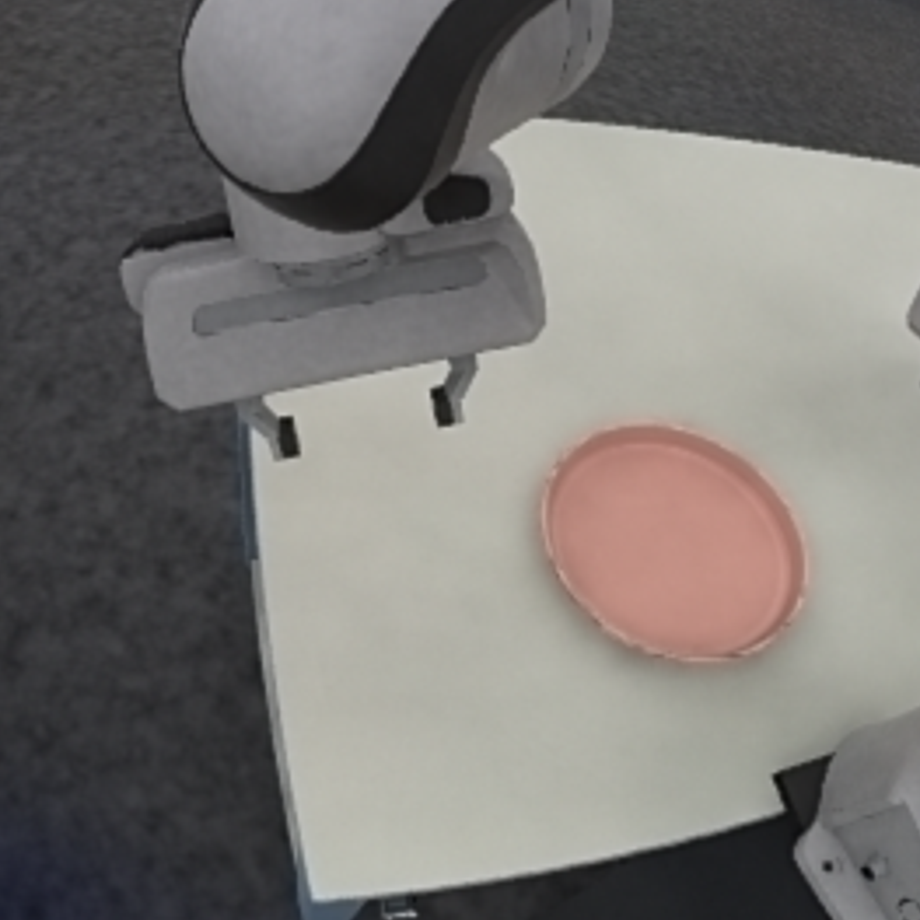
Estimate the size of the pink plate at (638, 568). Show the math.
Real size ≈ 20.0 cm
Opposite edges: (574, 444), (772, 643)
Size in pixels = √((772 - 574)² + (643 - 444)²) = 281 px
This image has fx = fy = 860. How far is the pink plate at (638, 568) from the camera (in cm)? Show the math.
Distance = focal length × real size / size in pixels = 860 × 20.0 / 281 = 61.2 cm
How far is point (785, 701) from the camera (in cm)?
54.1
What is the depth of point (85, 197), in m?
1.766
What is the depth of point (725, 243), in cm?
91.2
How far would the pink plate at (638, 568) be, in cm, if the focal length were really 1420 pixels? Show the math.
Distance = focal length × real size / size in pixels = 1420 × 20.0 / 281 = 101.1 cm
